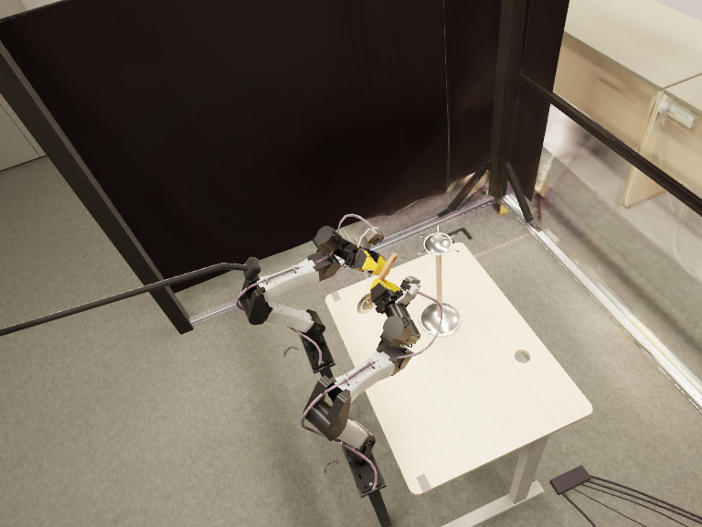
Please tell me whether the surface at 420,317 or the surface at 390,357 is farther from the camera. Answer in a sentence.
Ranking the surface at 420,317 and the surface at 390,357 by depth, the farther comes out as the surface at 420,317.
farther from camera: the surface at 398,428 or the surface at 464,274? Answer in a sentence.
Between the surface at 464,274 and the surface at 398,428, the one that lies farther from the camera is the surface at 464,274.
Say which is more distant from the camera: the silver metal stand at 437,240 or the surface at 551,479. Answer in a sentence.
Between the silver metal stand at 437,240 and the surface at 551,479, the more distant from the lens is the surface at 551,479.
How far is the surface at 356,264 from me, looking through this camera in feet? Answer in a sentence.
From the lens, the surface at 356,264 is about 4.7 ft away.
